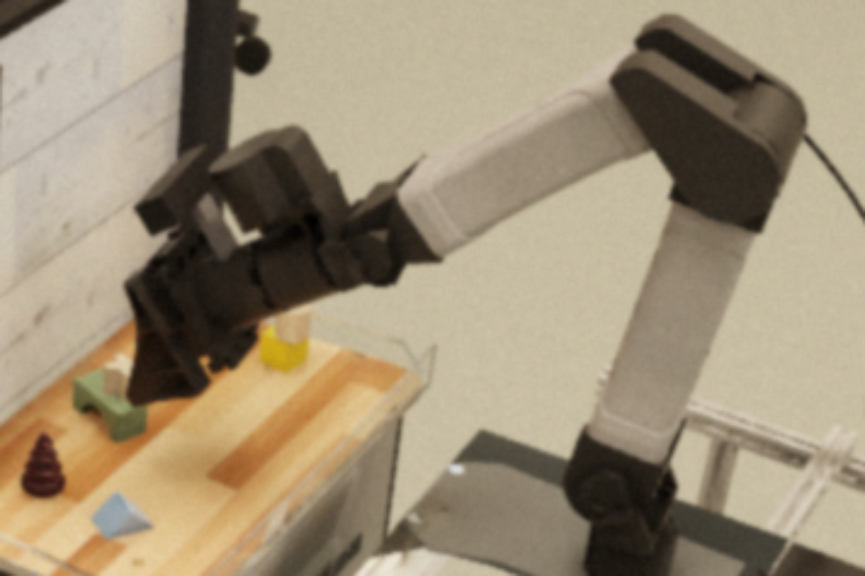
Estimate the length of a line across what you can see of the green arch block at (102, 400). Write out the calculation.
Physical span ≈ 7.0 cm
Opposite edges: (74, 379), (143, 432)
Apparent span = √((143 − 74)² + (432 − 379)²) = 87 px
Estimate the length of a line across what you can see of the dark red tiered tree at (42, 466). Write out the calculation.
Physical span ≈ 5.0 cm
Opposite edges: (42, 433), (42, 497)
Apparent span = 497 − 433 = 64 px
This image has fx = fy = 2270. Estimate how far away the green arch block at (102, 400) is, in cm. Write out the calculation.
Distance = focal length × physical span ÷ apparent span = 2270 × 7.0 ÷ 87 = 182.6 cm
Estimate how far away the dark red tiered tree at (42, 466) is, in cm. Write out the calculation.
Distance = focal length × physical span ÷ apparent span = 2270 × 5.0 ÷ 64 = 177.3 cm
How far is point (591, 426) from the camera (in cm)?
155.0
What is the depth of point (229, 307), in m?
1.62
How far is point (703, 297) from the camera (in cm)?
147.1
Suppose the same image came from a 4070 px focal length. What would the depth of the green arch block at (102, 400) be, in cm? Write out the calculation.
Distance = focal length × physical span ÷ apparent span = 4070 × 7.0 ÷ 87 = 327.5 cm
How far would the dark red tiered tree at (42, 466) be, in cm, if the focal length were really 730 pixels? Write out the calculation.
Distance = focal length × physical span ÷ apparent span = 730 × 5.0 ÷ 64 = 57.0 cm
